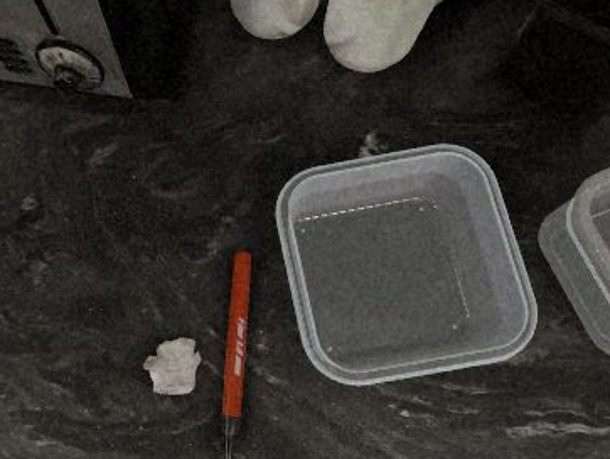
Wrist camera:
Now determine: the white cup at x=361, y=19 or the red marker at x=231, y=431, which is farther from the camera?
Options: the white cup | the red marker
the white cup
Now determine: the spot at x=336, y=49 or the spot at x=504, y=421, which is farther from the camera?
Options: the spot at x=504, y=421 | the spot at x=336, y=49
the spot at x=336, y=49
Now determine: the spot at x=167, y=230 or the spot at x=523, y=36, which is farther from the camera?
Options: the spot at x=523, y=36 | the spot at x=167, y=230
the spot at x=523, y=36
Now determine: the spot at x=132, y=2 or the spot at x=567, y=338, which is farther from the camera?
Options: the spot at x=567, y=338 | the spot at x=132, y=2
the spot at x=567, y=338
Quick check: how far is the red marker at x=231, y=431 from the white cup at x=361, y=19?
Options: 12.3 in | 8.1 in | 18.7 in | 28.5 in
12.3 in
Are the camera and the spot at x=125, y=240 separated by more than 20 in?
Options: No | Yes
No
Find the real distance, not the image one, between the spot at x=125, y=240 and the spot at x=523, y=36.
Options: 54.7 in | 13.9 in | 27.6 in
13.9 in
